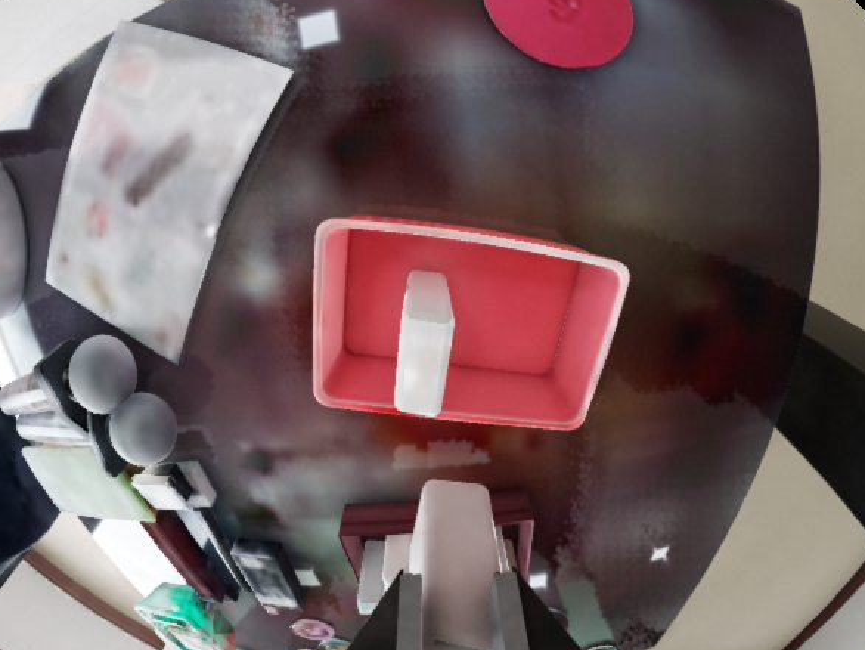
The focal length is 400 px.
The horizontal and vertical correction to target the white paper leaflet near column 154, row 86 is 6.9 inches left and 7.6 inches up.
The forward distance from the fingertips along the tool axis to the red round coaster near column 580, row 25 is 6.3 inches.
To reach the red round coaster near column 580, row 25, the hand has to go right.
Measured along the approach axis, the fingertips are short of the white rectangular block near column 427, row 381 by 3.4 inches.
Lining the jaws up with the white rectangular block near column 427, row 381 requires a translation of 0.3 inches left and 1.1 inches up.
